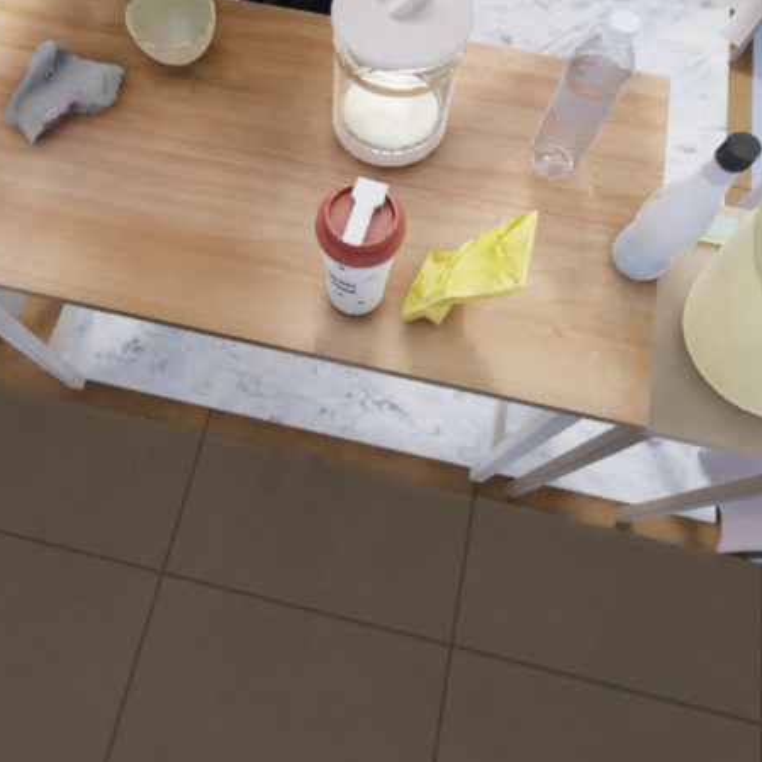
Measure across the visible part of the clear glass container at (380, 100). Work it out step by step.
Real size: about 13.6 cm
Endpoints: (334, 97), (449, 106)
Size in the image = sqrt((449 - 334)^2 + (106 - 97)^2) = 115 px
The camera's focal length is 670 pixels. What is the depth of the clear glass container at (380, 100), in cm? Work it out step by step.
Depth = focal length * real size / size in the image = 670 * 13.6 / 115 = 79.2 cm
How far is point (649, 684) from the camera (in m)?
1.303
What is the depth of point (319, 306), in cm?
78.5
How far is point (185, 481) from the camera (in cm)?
144.1
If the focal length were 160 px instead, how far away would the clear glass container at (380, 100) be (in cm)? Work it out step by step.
Depth = focal length * real size / size in the image = 160 * 13.6 / 115 = 18.9 cm
